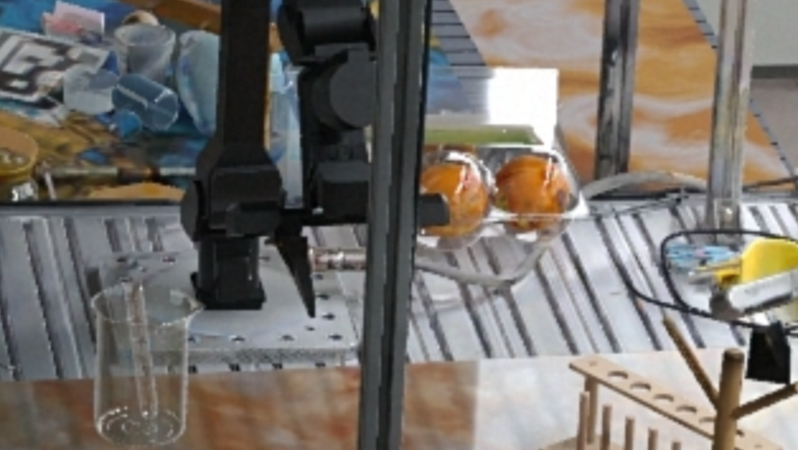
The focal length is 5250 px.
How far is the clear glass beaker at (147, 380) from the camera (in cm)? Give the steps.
True span ≈ 14.8 cm
Edge pixels: (147, 282), (147, 446)
Span in the image = 446 - 282 = 164 px
Distance from the camera = focal length × true span / span in the image = 5250 × 14.8 / 164 = 473.8 cm
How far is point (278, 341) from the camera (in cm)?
482.7
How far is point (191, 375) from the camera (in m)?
4.790
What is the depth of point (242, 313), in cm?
488.1
